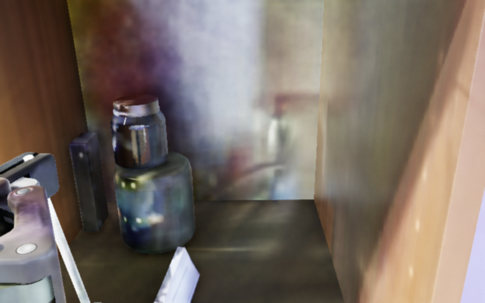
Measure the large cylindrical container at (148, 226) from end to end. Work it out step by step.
Real span ≈ 10.4 cm
Endpoints: (151, 168), (163, 252)
Span in pixels = √((163 - 151)² + (252 - 168)²) = 85 px
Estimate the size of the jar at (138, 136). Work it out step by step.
Real span ≈ 9.2 cm
Endpoints: (134, 94), (142, 169)
Span in pixels = √((142 - 134)² + (169 - 94)²) = 75 px
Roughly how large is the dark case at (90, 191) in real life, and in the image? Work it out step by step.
Real span ≈ 13.2 cm
Endpoints: (82, 132), (96, 231)
Span in pixels = √((96 - 82)² + (231 - 132)²) = 100 px
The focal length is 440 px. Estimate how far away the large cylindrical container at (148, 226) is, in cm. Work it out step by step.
Distance from the camera = focal length × real span / span in pixels = 440 × 10.4 / 85 = 53.8 cm
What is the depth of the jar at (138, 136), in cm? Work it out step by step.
Distance from the camera = focal length × real span / span in pixels = 440 × 9.2 / 75 = 54.0 cm
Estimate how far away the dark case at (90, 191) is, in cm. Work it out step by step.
Distance from the camera = focal length × real span / span in pixels = 440 × 13.2 / 100 = 58.1 cm
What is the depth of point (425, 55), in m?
0.24
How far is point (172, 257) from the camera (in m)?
0.53
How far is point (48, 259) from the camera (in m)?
0.14
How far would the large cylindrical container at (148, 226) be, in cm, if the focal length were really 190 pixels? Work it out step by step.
Distance from the camera = focal length × real span / span in pixels = 190 × 10.4 / 85 = 23.2 cm
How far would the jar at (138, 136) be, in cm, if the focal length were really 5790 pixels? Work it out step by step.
Distance from the camera = focal length × real span / span in pixels = 5790 × 9.2 / 75 = 710.2 cm
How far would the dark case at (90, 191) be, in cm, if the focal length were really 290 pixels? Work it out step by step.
Distance from the camera = focal length × real span / span in pixels = 290 × 13.2 / 100 = 38.3 cm
